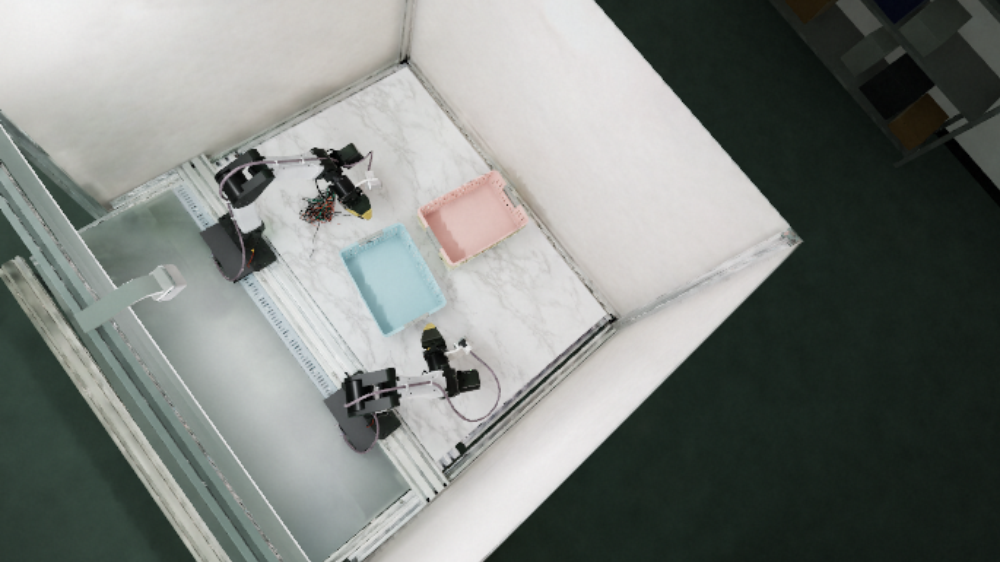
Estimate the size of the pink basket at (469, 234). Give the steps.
True size ~ 30.1 cm
Opposite edges: (432, 239), (513, 194)
Size in pixels = sqrt((513 - 432)**2 + (239 - 194)**2) = 93 px
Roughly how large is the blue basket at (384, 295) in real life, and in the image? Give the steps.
True size ~ 30.1 cm
Opposite edges: (368, 235), (416, 322)
Size in pixels = sqrt((416 - 368)**2 + (322 - 235)**2) = 99 px
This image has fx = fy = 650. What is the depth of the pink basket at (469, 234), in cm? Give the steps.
Distance from the camera = focal length * true size / size in pixels = 650 * 30.1 / 93 = 210.4 cm
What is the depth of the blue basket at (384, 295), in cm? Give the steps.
Distance from the camera = focal length * true size / size in pixels = 650 * 30.1 / 99 = 197.6 cm
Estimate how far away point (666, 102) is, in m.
1.41
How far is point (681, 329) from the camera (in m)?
1.44
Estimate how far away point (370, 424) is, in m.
1.84
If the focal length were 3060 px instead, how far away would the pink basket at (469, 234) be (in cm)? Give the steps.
Distance from the camera = focal length * true size / size in pixels = 3060 * 30.1 / 93 = 990.4 cm
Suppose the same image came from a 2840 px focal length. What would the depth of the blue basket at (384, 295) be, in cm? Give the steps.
Distance from the camera = focal length * true size / size in pixels = 2840 * 30.1 / 99 = 863.5 cm
